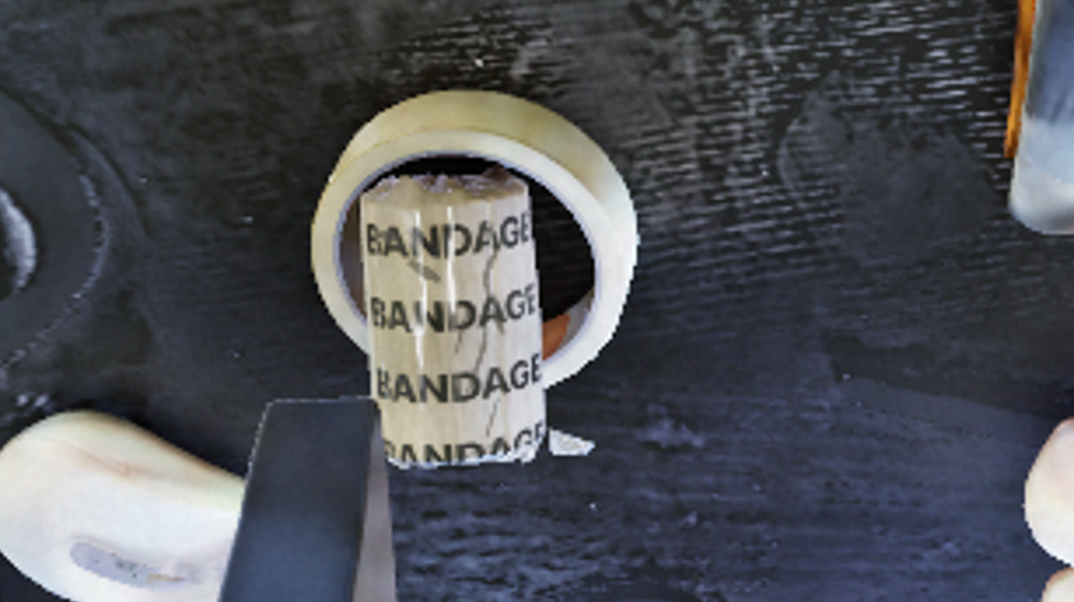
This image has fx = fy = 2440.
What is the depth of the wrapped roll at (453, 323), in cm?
68.9
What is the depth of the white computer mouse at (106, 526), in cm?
84.0
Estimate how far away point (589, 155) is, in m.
0.71
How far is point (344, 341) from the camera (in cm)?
77.1
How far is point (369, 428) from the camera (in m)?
0.15
